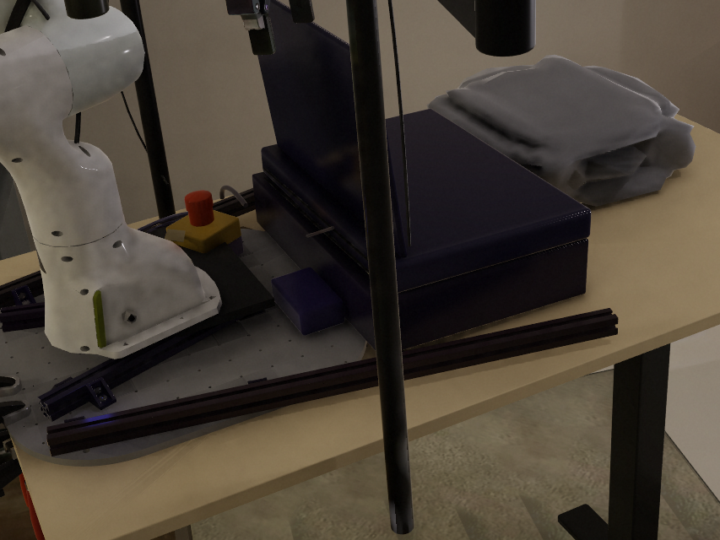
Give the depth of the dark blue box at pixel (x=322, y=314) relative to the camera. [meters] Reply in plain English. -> Measured from the camera, the dark blue box at pixel (x=322, y=314) is 1.41 m away.
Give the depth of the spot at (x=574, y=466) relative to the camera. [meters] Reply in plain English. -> Measured from the camera, the spot at (x=574, y=466) is 2.64 m away.
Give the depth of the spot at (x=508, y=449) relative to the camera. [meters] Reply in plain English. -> Measured from the camera, the spot at (x=508, y=449) is 2.71 m away.
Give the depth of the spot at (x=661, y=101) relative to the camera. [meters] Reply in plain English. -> Measured from the camera, the spot at (x=661, y=101) is 1.76 m away.
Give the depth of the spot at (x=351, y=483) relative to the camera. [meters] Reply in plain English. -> Measured from the camera, the spot at (x=351, y=483) is 2.65 m away.
